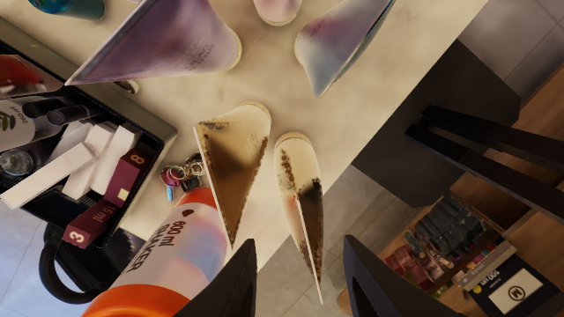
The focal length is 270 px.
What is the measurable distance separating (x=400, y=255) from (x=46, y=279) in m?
1.40

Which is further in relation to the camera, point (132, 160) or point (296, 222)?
point (132, 160)

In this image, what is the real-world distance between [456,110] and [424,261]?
0.74 m

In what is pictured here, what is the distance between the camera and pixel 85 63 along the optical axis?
116 mm

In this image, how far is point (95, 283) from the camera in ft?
2.28

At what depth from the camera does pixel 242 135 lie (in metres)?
0.18

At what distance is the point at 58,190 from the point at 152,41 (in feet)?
1.02

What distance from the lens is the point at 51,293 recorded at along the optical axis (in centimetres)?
61.5

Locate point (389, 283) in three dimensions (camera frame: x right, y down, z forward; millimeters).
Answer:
(27, 32, 68)

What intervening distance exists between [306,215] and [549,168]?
76.3cm

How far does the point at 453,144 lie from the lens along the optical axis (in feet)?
2.71

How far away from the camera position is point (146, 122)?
0.936 feet

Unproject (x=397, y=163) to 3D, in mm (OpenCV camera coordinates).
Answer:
(492, 21, 1146)

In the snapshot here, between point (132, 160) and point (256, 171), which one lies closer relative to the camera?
point (256, 171)

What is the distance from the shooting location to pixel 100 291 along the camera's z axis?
0.67 metres

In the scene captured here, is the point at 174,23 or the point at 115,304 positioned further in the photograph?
the point at 115,304

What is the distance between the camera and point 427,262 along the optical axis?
4.250ft
